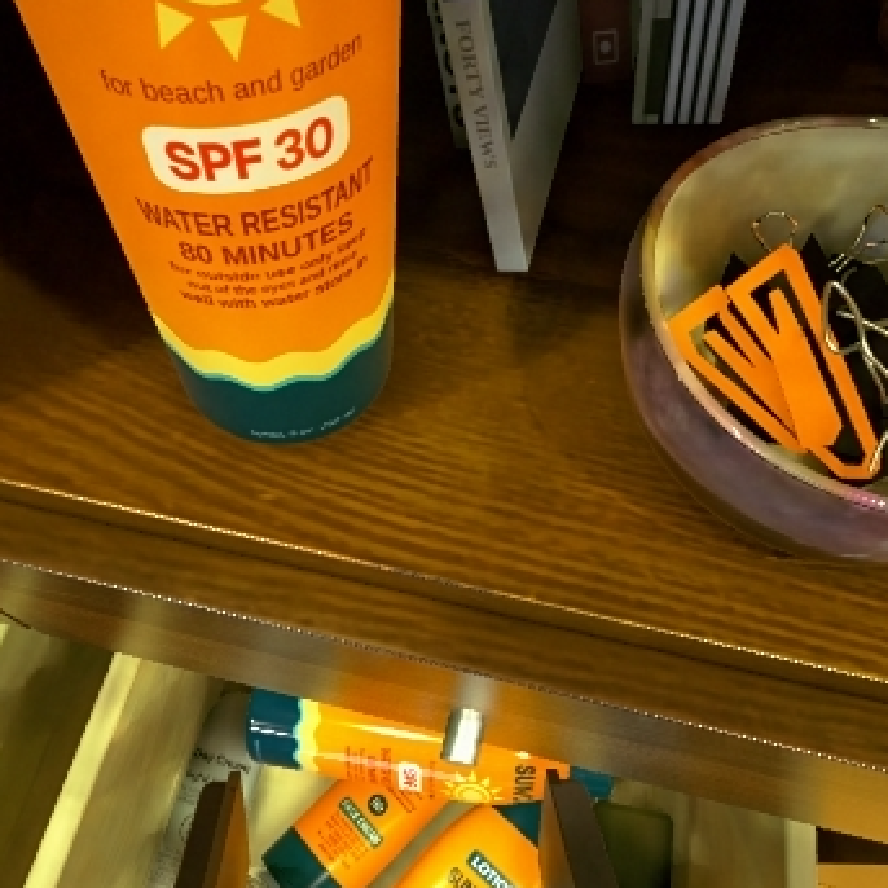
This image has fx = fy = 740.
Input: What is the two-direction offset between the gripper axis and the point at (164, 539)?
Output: You'd move 2.4 in to the left and 0.7 in up.
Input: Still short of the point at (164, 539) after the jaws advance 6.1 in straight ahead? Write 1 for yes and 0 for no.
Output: 0
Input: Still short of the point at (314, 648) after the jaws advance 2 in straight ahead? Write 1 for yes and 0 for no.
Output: 1
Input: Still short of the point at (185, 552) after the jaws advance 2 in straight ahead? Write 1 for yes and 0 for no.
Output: 1
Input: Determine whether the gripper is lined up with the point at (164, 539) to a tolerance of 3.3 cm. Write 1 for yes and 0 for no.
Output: 0
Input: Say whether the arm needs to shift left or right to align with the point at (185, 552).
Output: The answer is left.
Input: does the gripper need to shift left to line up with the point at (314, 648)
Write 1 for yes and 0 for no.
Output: 1
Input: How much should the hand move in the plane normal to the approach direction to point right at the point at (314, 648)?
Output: The sideways and vertical offset from the gripper's axis to the point at (314, 648) is 0.8 in to the left and 0.5 in down.
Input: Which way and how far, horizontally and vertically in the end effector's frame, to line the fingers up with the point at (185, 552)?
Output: The sideways and vertical offset from the gripper's axis to the point at (185, 552) is 2.2 in to the left and 0.6 in up.
